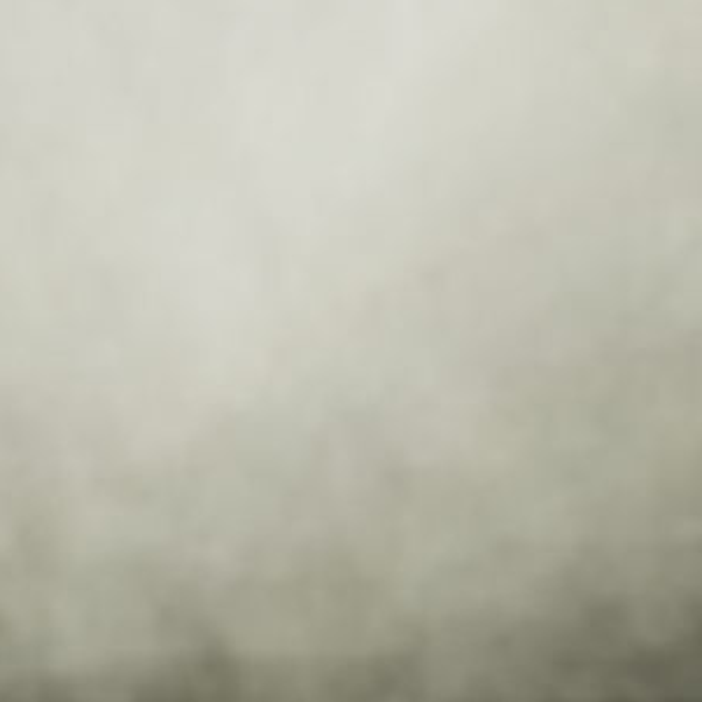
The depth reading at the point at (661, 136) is 0.067 m.
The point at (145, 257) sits 0.074 m from the camera.
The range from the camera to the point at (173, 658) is 0.088 m.
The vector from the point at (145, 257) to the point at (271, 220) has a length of 0.009 m.
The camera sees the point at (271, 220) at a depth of 0.072 m.
